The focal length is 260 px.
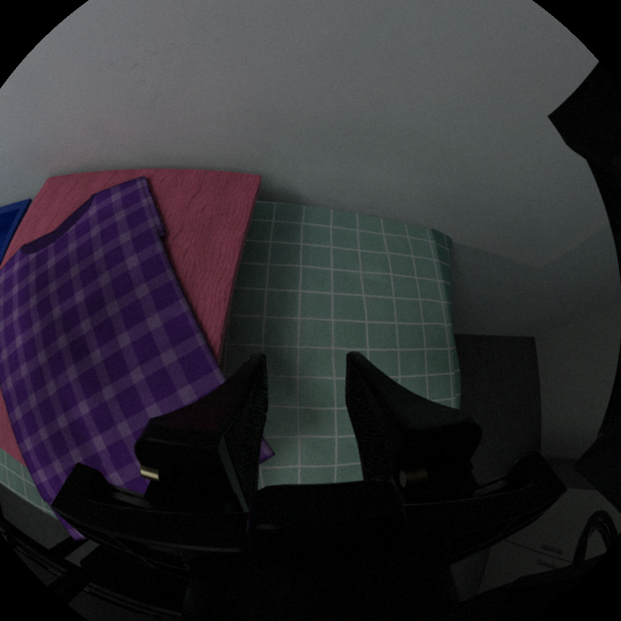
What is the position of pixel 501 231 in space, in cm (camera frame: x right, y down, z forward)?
(40.9, -17.0, 44.3)

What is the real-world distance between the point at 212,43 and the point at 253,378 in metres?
0.32

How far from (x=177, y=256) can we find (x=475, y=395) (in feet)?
4.84

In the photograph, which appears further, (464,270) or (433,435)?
(464,270)

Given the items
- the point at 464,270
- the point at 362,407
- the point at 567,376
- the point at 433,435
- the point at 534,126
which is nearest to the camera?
the point at 433,435

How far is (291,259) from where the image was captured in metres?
0.38

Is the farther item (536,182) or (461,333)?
(461,333)

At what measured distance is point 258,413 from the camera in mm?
95

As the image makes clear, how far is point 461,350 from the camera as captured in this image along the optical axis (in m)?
1.25

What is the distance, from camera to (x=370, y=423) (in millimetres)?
82

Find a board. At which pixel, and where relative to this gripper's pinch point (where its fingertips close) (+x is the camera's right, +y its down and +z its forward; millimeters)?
(216, 241), offset (-103, -105, 153)

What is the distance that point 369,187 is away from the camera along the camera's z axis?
382 mm

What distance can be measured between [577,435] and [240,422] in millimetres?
1996

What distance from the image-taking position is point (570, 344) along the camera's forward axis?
1082 mm

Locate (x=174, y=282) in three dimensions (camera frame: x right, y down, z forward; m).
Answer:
(-0.140, -0.029, 0.247)

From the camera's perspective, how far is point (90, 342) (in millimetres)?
208

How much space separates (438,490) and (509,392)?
171.5cm

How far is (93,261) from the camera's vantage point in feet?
0.77
